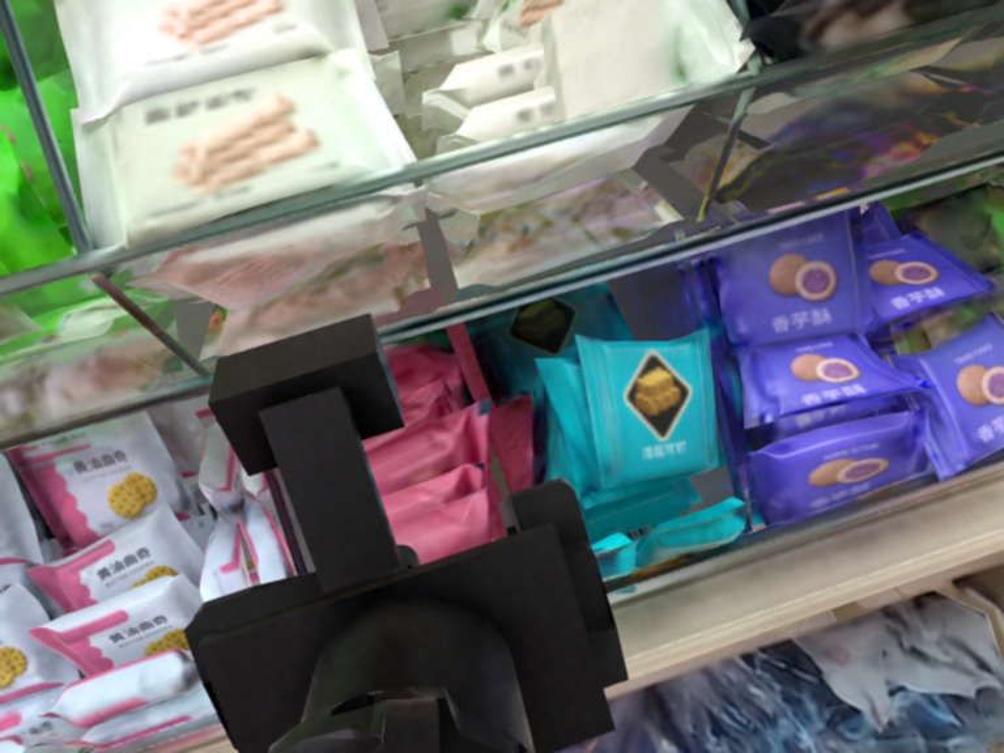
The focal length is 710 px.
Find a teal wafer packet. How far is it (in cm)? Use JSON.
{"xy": [660, 416], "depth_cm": 30.4}
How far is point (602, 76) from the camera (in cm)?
22.4
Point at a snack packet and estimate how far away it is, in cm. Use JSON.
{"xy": [290, 122], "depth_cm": 20.6}
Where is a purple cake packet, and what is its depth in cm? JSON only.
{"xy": [845, 451], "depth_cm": 31.5}
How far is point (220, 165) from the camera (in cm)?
20.1
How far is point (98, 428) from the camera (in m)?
0.34
